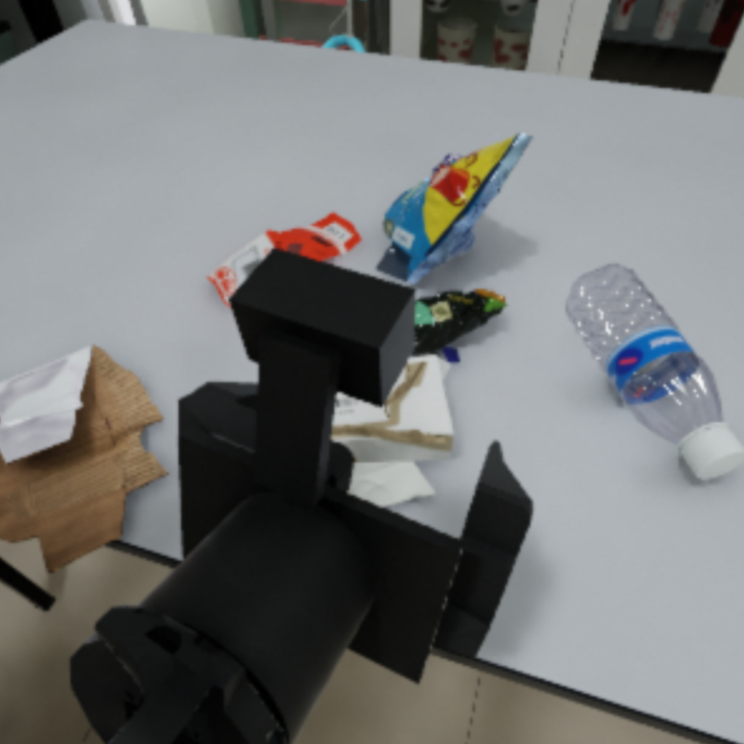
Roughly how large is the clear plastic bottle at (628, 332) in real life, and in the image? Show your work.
True span ≈ 13.5 cm
Opposite edges: (587, 274), (697, 429)
Span in the image = √((697 − 587)² + (429 − 274)²) = 190 px
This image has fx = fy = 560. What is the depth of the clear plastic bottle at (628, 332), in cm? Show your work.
Depth = focal length × true span / span in the image = 560 × 13.5 / 190 = 39.8 cm
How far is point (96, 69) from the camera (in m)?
0.786
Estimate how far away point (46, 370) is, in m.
0.389
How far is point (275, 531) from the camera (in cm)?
16.5
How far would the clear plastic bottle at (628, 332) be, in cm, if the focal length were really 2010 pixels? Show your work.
Depth = focal length × true span / span in the image = 2010 × 13.5 / 190 = 142.8 cm
